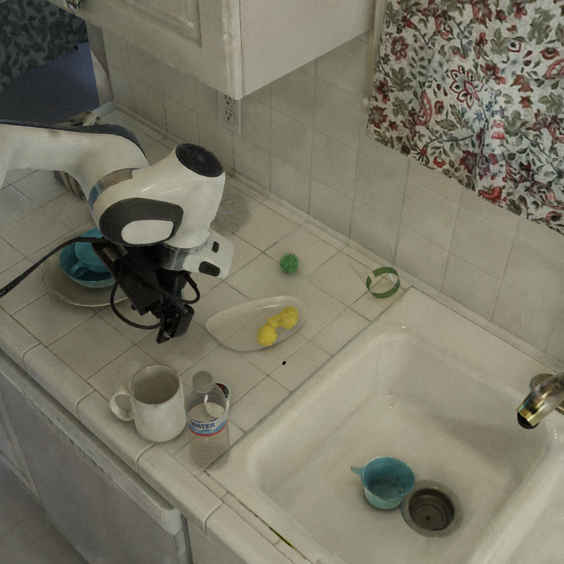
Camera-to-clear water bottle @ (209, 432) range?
Approximately 117cm
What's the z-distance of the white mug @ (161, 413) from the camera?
Approximately 123cm
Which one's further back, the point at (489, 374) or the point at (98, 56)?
The point at (98, 56)
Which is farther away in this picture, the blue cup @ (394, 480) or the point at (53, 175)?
The point at (53, 175)
